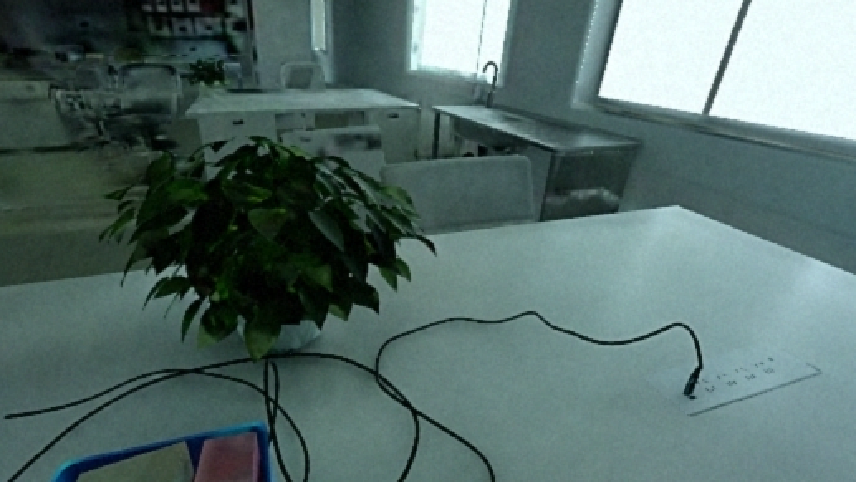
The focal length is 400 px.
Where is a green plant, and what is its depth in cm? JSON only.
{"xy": [313, 252], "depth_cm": 48.5}
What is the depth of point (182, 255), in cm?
53.1
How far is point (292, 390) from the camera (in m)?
0.569
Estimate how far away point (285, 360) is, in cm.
62.1
